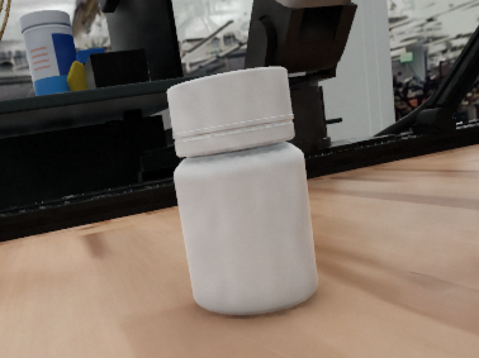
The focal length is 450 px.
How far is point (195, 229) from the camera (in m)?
0.14
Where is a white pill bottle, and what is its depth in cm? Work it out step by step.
Pixel: (274, 268)
Edges: (236, 150), (262, 313)
Size in the image = sqrt((262 - 236)^2 + (313 - 150)^2) = 165 px
True size: about 4.9 cm
Depth = focal length * true size / size in the image = 450 * 4.9 / 165 = 13.4 cm
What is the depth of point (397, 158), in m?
0.44
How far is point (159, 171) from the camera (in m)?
0.90
